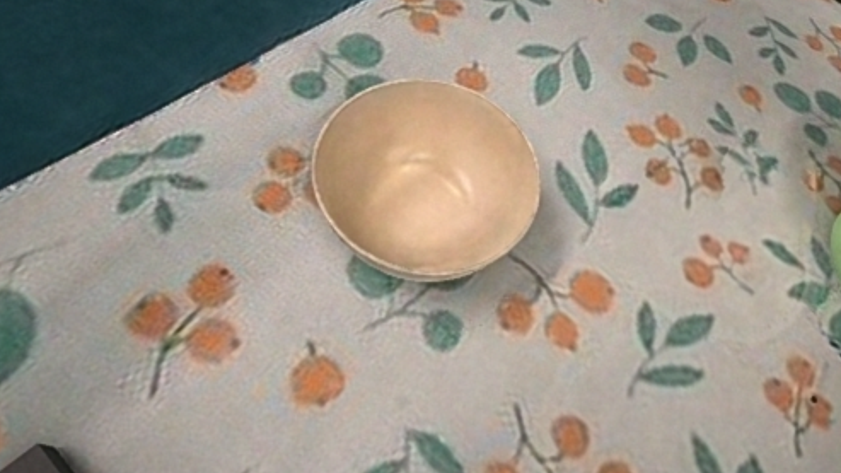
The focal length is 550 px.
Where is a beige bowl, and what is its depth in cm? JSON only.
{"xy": [406, 195], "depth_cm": 32.7}
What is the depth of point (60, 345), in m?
0.251
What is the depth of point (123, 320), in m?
0.263
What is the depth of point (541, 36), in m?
0.432
